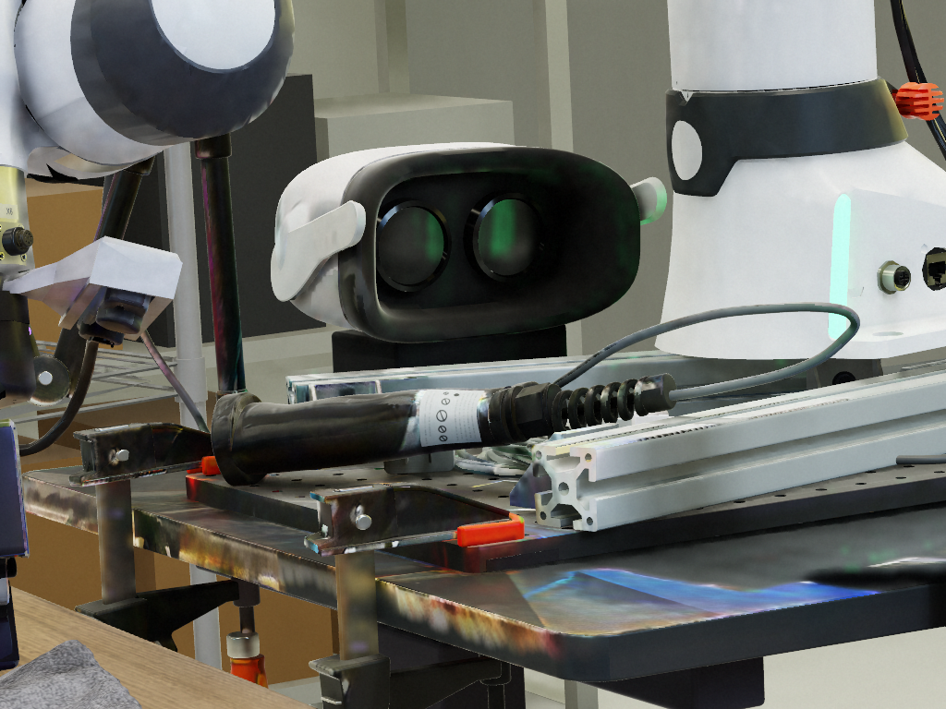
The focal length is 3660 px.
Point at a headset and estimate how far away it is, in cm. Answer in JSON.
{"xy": [418, 254], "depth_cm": 207.1}
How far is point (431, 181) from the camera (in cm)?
208.0
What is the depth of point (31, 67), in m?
1.650
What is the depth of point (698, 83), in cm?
193.5
